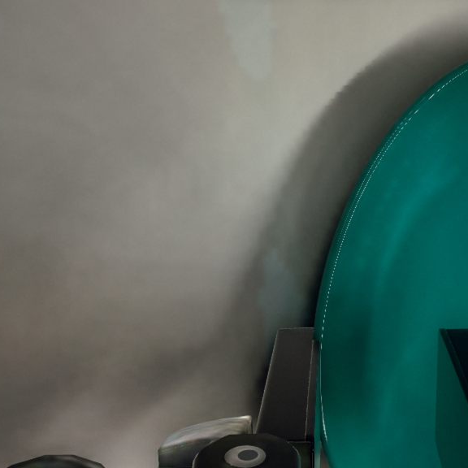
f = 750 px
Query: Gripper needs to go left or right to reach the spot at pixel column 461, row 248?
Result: right
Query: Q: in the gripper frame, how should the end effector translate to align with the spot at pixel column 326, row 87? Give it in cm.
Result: 0.8 cm to the left, 4.9 cm up
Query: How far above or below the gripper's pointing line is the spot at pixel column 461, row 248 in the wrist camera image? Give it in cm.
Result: 1.7 cm up
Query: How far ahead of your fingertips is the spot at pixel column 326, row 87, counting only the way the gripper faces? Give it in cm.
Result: 0.9 cm
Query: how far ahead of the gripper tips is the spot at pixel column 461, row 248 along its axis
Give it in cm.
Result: 2.4 cm
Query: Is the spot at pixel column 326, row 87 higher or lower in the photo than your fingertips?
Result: higher
